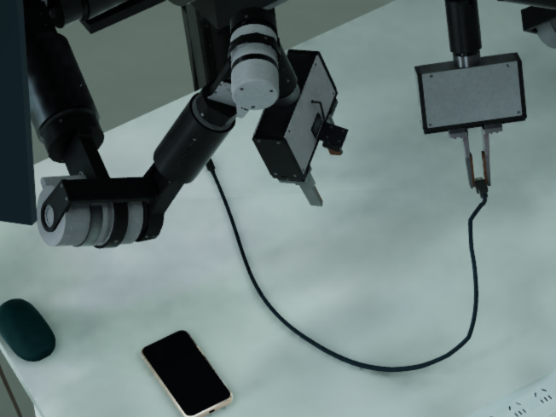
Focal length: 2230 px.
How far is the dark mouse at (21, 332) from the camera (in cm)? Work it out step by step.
Physical span ≈ 6.2 cm
Edge pixels: (7, 343), (42, 317)
Span in the image = √((42 - 7)² + (343 - 317)²) = 44 px
Depth = focal length · physical span / span in the image = 2230 · 6.2 / 44 = 314.2 cm
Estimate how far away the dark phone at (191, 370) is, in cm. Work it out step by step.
Physical span ≈ 7.4 cm
Edge pixels: (165, 390), (207, 360)
Span in the image = √((207 - 165)² + (390 - 360)²) = 52 px
Depth = focal length · physical span / span in the image = 2230 · 7.4 / 52 = 317.3 cm
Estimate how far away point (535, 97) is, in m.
3.395
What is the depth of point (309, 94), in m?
2.766
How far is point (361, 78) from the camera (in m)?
3.468
